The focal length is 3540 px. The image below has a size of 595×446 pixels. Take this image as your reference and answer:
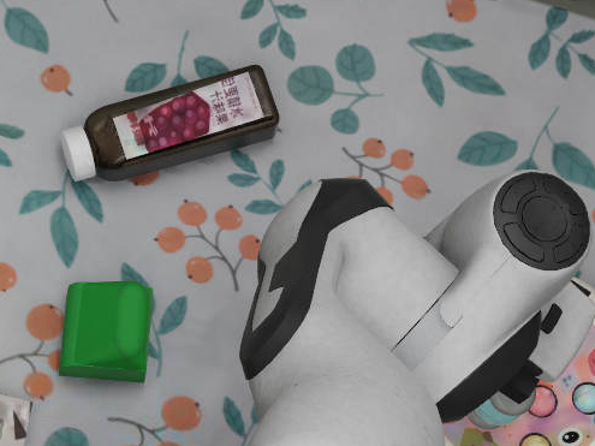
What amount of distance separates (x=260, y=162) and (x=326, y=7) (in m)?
0.140

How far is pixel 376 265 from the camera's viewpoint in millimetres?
2287

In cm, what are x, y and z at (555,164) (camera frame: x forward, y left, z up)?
(278.5, -20.3, 4.6)

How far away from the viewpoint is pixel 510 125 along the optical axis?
2790 millimetres

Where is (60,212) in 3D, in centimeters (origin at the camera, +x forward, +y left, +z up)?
(272.8, 18.3, 0.8)

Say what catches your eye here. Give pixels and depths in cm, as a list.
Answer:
- dark brown bottle [189, 106]: 271.7 cm
- green toy block [106, 323]: 265.1 cm

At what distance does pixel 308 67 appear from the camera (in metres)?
2.784

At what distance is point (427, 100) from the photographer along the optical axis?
278.8 centimetres

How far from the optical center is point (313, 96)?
9.114ft

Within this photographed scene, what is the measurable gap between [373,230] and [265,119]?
17.33 inches

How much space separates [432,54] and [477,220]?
518 millimetres

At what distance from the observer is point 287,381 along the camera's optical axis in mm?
2104

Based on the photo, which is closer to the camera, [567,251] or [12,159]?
[567,251]

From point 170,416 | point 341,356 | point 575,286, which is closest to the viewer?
point 341,356

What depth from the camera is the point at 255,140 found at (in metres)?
2.743

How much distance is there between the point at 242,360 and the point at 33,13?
68.4cm

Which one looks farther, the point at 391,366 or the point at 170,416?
the point at 170,416

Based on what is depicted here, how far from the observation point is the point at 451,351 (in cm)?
228.6
